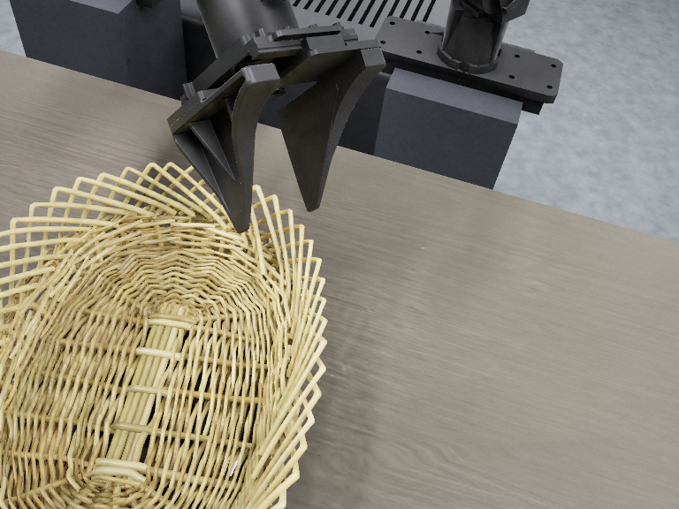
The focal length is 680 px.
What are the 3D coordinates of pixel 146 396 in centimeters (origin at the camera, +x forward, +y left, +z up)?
(45.0, 12.7, -9.3)

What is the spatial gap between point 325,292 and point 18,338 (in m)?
0.219

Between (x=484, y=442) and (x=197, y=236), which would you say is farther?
(x=197, y=236)

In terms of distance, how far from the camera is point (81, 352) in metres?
0.463

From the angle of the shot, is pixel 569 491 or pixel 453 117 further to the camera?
pixel 453 117

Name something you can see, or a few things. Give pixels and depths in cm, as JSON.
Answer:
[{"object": "tan wicker basket", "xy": [199, 272], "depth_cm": 51.7}]

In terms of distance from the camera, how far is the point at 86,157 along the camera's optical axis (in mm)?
602

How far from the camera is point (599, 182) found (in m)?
1.756

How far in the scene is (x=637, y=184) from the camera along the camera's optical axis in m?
1.766

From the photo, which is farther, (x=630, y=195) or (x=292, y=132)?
(x=630, y=195)

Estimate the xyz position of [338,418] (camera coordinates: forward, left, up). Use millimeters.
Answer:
(469, 1, -112)

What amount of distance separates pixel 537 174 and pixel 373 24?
0.940m

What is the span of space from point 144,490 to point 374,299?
21.8 cm

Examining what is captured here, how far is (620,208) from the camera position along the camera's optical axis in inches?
66.98

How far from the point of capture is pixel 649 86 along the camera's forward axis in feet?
6.721

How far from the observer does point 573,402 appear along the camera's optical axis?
49.6cm

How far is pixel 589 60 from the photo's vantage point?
210.3 centimetres

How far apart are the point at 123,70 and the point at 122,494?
550 millimetres
